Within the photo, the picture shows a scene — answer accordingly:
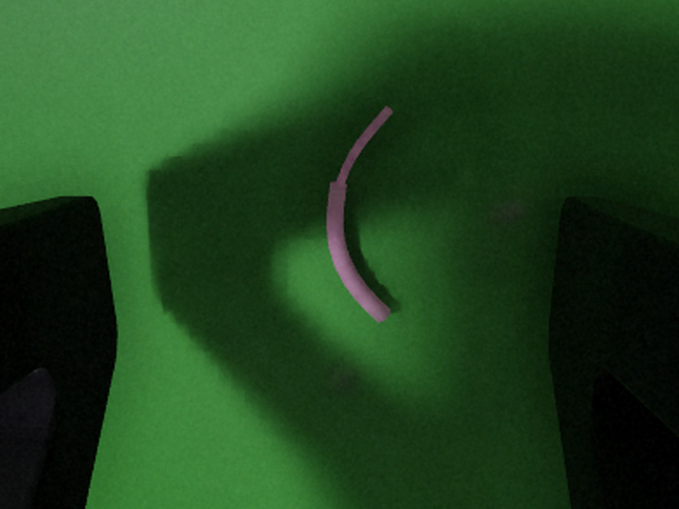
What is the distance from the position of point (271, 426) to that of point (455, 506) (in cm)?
2.1

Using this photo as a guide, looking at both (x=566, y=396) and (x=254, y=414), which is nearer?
(x=566, y=396)

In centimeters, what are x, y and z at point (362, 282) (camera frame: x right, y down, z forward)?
(0.2, 0.2, 8.3)

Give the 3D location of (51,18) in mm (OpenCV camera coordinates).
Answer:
(-23, -19, 74)

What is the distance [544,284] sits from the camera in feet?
0.277

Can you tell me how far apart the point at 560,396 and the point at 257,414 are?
3.3 centimetres

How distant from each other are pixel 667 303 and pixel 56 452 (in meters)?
0.041

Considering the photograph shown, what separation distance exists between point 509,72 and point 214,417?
0.147 feet

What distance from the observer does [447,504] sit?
99 millimetres

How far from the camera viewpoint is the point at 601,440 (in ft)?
0.205

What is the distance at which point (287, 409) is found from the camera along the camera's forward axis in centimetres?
9.3

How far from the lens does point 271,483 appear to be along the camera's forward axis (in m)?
0.098

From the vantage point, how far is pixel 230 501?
10.0 centimetres

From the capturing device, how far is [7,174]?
3.19 inches

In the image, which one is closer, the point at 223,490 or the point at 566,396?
the point at 566,396

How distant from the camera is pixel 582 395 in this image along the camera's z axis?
6.5cm
